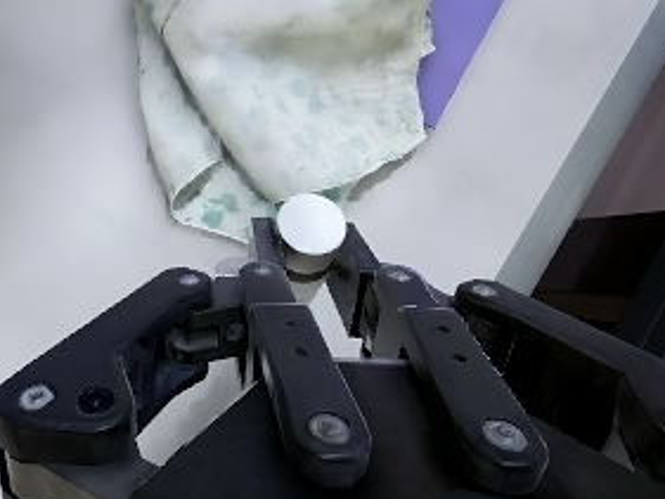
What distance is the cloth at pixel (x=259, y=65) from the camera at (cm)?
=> 28.9
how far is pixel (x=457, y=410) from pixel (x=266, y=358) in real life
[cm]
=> 3.1
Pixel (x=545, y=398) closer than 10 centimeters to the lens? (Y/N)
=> N.
